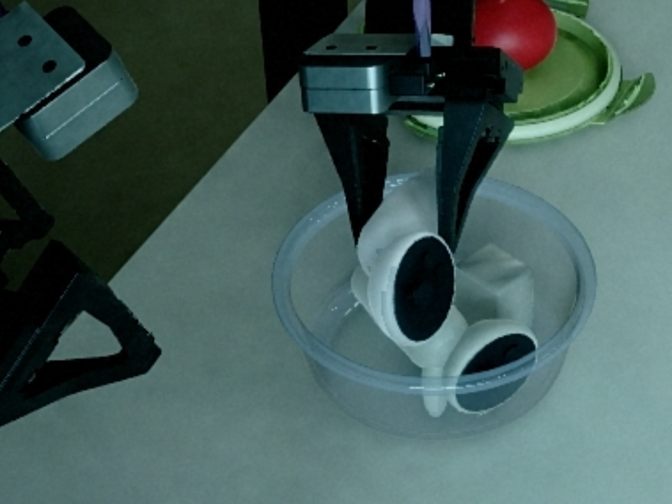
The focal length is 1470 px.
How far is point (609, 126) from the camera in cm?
96.2

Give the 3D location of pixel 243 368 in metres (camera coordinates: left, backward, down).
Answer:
(0.051, -0.811, 0.064)

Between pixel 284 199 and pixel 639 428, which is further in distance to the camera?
pixel 284 199

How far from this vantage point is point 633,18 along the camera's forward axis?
106.0cm

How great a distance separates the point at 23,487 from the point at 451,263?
0.803 feet

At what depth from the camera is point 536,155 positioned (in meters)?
0.94

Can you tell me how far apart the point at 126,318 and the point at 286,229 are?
372mm

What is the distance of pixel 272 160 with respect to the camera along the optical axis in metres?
0.95

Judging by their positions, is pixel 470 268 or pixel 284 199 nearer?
pixel 470 268

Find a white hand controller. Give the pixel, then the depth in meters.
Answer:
(401, 306), 0.705 meters

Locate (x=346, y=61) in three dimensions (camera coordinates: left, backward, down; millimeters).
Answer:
(-5, -678, -88)

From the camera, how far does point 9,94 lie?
1.626 ft

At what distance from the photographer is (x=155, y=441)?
774 millimetres

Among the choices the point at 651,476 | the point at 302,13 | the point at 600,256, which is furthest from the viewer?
the point at 302,13

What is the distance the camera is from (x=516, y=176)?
927mm

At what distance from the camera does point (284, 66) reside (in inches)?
50.35

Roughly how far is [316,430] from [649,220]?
25.6 cm

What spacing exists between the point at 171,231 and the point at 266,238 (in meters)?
0.06
